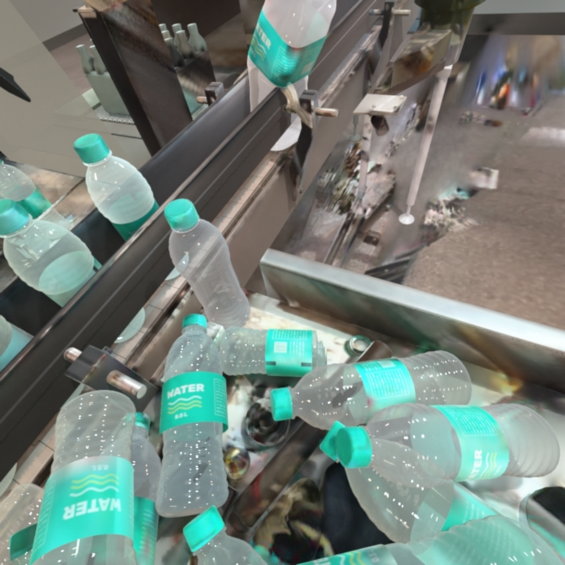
What is the direct line distance between the brown pipe at pixel (281, 461) and the surface at (115, 114)?
134.3 cm
Depth order question: does the unlabelled bottle at pixel (225, 298) come after the brown pipe at pixel (281, 461) going away from the camera? Yes or no?
yes
Which sits closer to the camera, the plastic bottle at pixel (479, 436) or the surface at (133, 347), in this frame?
the plastic bottle at pixel (479, 436)
How much more remote from the camera is the surface at (384, 113) than the surface at (384, 304)?
36.1 cm
Which one's nearer, the surface at (148, 404) or the clear bottle at pixel (41, 263)?
the clear bottle at pixel (41, 263)
Tell me the distance from the viewpoint to the surface at (244, 209).
57.3 cm
